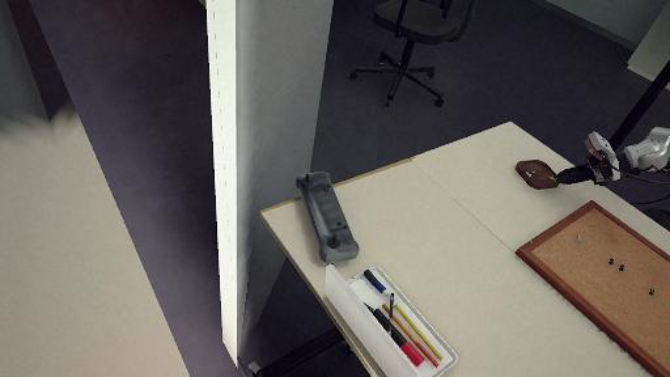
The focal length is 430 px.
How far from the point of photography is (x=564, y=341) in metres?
0.720

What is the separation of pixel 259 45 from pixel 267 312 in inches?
41.03

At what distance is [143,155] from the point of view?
199.3 cm

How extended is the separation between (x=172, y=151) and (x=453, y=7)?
1614 mm

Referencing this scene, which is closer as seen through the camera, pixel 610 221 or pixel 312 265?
pixel 312 265

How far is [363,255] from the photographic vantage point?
2.559 feet

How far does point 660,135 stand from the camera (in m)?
0.888

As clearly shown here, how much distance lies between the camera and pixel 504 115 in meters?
2.810

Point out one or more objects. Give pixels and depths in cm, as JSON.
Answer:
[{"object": "brown tray", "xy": [542, 183], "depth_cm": 100.7}, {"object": "white open pen case", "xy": [376, 341], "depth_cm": 58.6}, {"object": "cork board", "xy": [590, 280], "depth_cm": 81.0}]

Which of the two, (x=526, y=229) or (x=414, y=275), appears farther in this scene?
(x=526, y=229)

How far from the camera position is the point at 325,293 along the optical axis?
2.324 feet

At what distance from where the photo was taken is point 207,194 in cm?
188.0

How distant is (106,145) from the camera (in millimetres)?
1998

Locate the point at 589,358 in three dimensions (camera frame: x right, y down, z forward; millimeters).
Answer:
(420, 280, 704)

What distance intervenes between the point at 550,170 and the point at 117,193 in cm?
163.4

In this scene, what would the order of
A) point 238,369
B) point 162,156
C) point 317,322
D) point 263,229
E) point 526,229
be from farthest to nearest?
point 162,156 > point 317,322 > point 238,369 > point 263,229 > point 526,229

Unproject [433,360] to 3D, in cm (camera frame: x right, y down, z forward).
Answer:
(14.8, 25.7, 63.8)

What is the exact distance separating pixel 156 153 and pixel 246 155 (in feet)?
4.435
